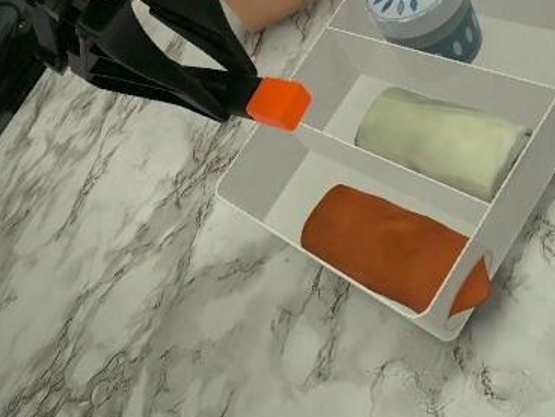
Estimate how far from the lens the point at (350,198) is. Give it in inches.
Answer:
about 13.7 inches
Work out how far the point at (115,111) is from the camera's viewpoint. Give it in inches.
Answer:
about 23.0 inches
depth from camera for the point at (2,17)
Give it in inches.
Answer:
about 32.4 inches
